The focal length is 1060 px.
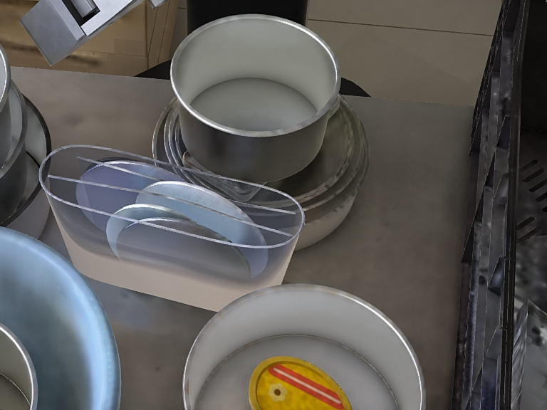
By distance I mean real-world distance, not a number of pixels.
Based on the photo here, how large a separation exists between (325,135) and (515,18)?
21.0cm

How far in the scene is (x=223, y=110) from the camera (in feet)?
3.354

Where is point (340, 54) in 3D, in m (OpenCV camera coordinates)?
(0.136, -0.305, 2.149)

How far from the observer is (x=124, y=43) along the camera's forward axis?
173.7 cm

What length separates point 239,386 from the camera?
0.918 metres

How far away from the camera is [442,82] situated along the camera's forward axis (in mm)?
2115

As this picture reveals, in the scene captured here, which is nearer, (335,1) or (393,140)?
(393,140)

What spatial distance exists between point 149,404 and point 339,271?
22.2cm

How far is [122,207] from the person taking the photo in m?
0.899

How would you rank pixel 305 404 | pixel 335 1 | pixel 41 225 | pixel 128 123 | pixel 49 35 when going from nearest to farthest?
pixel 49 35, pixel 305 404, pixel 41 225, pixel 128 123, pixel 335 1

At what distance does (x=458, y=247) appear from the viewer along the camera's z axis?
102.7cm

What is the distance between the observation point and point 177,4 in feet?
7.206

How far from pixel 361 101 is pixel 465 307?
0.277 m

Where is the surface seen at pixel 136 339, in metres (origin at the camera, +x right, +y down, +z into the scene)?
(-0.122, 0.119, 0.943)

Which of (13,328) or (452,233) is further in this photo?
(452,233)

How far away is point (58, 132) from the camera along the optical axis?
1.088 meters

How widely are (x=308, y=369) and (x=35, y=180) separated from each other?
349 mm

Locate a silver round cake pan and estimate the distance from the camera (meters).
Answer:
(399, 356), 0.888 meters
